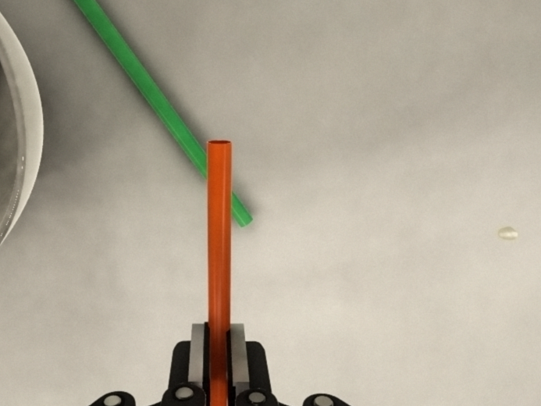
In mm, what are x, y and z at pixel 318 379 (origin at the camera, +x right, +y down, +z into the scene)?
(28, 107, 306)

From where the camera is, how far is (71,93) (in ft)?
0.81

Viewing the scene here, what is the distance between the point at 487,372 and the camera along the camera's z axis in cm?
31.2

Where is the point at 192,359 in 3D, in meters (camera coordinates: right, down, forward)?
(-0.025, 0.050, 0.159)

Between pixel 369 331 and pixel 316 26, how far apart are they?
172 millimetres

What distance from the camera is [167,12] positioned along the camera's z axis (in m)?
0.24

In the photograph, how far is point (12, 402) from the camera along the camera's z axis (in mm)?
295

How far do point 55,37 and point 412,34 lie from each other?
0.17 m

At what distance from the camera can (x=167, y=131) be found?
0.843 feet

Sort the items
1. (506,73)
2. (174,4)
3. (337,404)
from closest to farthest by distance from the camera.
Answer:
(337,404), (174,4), (506,73)

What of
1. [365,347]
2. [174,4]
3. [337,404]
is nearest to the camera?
[337,404]

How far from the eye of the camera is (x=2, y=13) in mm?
235

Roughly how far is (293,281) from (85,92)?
151 millimetres

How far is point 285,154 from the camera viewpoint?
0.27 metres

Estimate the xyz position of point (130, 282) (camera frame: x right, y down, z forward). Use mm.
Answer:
(-80, 45, 279)

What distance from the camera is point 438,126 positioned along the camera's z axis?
10.53 inches

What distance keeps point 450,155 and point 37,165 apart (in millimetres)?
202

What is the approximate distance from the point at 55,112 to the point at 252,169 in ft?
0.35

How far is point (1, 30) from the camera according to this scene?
17.1 cm

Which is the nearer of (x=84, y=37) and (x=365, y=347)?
(x=84, y=37)

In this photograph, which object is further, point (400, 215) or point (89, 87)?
point (400, 215)

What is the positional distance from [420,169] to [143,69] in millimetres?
151

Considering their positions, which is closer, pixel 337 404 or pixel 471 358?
pixel 337 404
